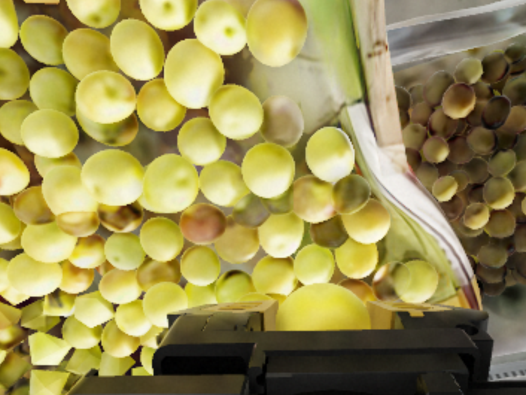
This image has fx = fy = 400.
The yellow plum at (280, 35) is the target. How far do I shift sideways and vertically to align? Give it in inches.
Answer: 0.9 left and 5.4 up
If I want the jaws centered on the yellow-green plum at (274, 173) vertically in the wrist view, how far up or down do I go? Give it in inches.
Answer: 2.0 up
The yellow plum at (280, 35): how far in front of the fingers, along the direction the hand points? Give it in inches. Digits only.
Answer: 4.7
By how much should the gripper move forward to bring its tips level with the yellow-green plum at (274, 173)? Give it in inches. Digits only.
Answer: 5.1
